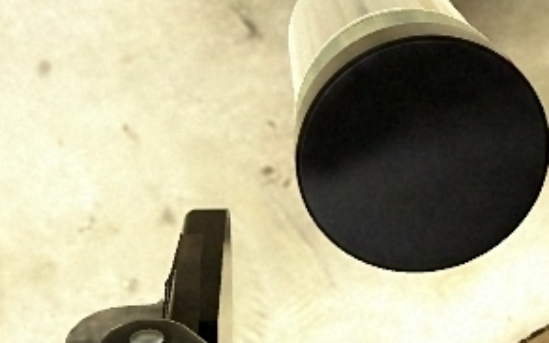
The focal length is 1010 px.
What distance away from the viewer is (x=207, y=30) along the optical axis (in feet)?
0.972

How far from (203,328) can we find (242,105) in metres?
0.188

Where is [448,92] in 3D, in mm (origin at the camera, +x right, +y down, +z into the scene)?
(33, -15, 193)

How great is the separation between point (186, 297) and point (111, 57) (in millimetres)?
183

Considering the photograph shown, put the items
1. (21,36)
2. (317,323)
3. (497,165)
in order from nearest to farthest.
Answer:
(497,165)
(21,36)
(317,323)

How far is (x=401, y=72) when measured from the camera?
191 mm

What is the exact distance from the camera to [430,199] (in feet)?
0.660

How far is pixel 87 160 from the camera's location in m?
0.310

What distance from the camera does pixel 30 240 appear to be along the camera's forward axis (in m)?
0.320

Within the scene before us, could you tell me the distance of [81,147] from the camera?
30.9 centimetres

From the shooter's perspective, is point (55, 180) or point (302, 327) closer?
point (55, 180)

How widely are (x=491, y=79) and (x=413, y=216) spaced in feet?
0.102

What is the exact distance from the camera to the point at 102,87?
0.302 metres

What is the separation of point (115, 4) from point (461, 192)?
135 mm

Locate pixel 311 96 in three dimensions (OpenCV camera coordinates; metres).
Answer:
(0.007, -0.015, 0.196)

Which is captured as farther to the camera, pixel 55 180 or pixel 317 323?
pixel 317 323

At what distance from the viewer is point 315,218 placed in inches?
7.95

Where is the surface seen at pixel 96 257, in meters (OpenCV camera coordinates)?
(-0.057, 0.028, 0.323)

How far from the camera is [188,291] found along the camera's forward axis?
0.418ft

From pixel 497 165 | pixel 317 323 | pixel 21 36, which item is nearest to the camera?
pixel 497 165

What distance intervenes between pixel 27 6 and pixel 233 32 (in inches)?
2.38
